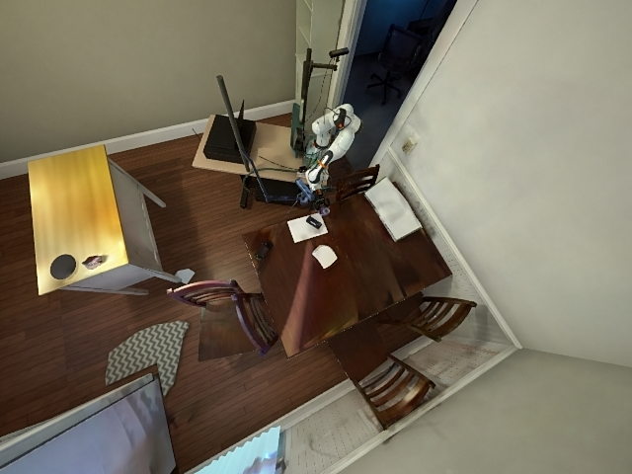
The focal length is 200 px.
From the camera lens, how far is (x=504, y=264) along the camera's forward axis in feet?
4.406

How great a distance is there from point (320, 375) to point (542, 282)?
6.280 ft

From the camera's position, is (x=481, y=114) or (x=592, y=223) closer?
(x=592, y=223)

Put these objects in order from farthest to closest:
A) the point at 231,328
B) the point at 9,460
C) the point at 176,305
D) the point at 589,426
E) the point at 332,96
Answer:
the point at 332,96, the point at 176,305, the point at 231,328, the point at 9,460, the point at 589,426

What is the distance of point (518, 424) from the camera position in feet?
3.106

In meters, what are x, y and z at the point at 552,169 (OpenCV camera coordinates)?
(1.134, -0.324, 0.976)

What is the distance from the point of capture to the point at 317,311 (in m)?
1.532

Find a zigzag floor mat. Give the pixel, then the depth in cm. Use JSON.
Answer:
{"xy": [165, 336], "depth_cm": 199.9}

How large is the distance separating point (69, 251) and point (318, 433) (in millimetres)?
2147

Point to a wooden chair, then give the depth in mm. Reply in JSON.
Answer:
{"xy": [344, 183], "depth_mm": 1758}

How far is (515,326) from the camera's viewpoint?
1420 mm

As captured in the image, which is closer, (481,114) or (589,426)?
(589,426)

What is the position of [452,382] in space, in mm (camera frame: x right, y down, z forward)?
(939, 1000, 1398)

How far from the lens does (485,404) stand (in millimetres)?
1126

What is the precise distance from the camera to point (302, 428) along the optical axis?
1.659m

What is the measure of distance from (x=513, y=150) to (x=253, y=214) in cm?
234.6

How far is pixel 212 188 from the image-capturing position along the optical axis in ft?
8.524

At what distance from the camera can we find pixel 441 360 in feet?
5.590

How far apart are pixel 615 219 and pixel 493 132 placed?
2.110 ft
